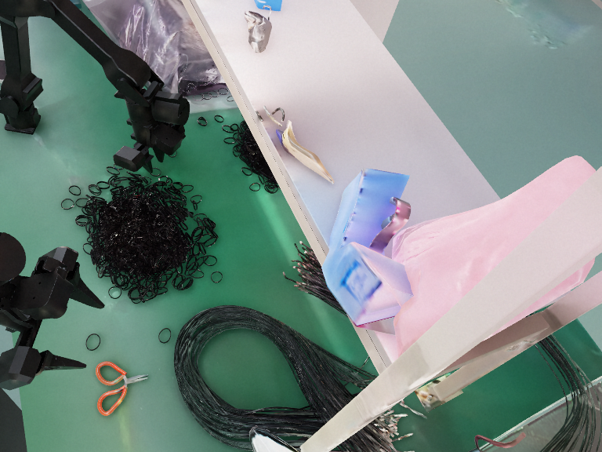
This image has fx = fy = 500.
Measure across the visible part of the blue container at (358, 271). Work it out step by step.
True size ~ 21.2 cm
Edge pixels: (363, 167), (369, 329)
Apparent size = sqrt((369 - 363)**2 + (329 - 167)**2) = 162 px
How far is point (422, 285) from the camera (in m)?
0.540
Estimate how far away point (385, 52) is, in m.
0.963
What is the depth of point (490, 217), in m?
0.516
